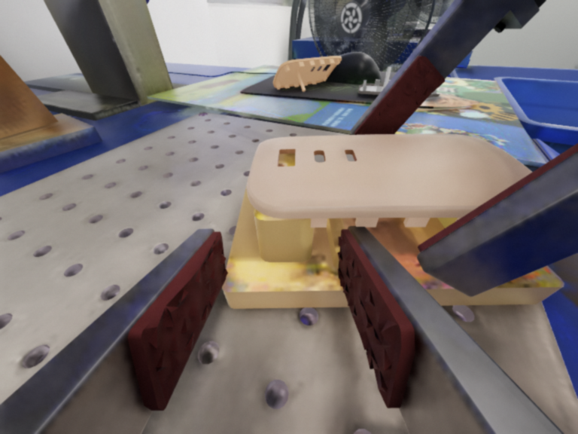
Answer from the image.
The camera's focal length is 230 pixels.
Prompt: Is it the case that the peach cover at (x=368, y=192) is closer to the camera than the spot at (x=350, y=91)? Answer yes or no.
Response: yes

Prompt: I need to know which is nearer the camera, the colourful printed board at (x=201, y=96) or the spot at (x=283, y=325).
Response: The spot at (x=283, y=325) is closer to the camera.

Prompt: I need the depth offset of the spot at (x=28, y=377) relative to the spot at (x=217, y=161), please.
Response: Looks like -9.8 centimeters.

